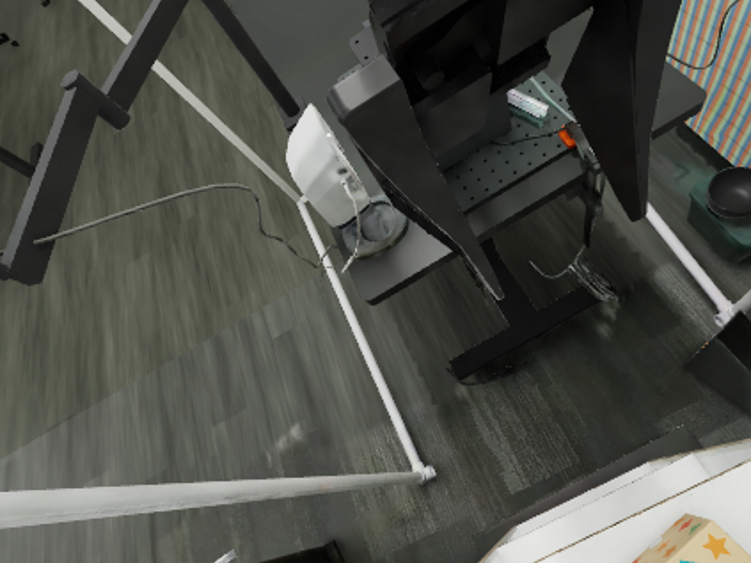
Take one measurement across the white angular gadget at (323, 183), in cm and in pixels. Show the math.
Real size ≈ 21.2 cm
Edge pixels: (288, 142), (383, 253)
Apparent size = √((383 − 288)² + (253 − 142)²) = 146 px
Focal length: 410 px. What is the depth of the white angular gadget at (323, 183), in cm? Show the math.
Distance from the camera = focal length × real size ÷ apparent size = 410 × 21.2 ÷ 146 = 59.5 cm
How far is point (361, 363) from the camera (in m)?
1.63
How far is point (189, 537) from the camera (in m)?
1.59
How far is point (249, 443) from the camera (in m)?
1.65
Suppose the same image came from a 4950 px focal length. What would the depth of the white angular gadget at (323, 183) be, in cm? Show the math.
Distance from the camera = focal length × real size ÷ apparent size = 4950 × 21.2 ÷ 146 = 718.8 cm
